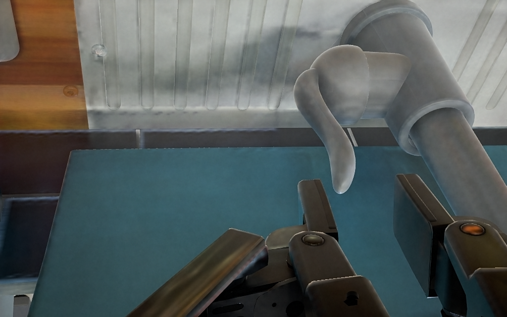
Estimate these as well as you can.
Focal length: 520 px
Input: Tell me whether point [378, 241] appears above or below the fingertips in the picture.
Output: Below.
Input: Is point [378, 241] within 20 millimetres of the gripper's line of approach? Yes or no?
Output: No.
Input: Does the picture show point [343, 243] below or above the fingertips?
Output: Below.
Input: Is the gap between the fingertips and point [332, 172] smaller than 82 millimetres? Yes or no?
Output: Yes.
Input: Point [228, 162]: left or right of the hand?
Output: Left.
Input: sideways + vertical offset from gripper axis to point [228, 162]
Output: Left by 46 millimetres, down by 14 millimetres.
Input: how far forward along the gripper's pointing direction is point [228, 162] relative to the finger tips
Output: 76 millimetres.
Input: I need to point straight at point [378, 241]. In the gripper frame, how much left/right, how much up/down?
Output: Right by 19 millimetres, down by 37 millimetres.
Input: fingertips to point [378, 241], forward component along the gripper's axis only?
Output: 42 millimetres.
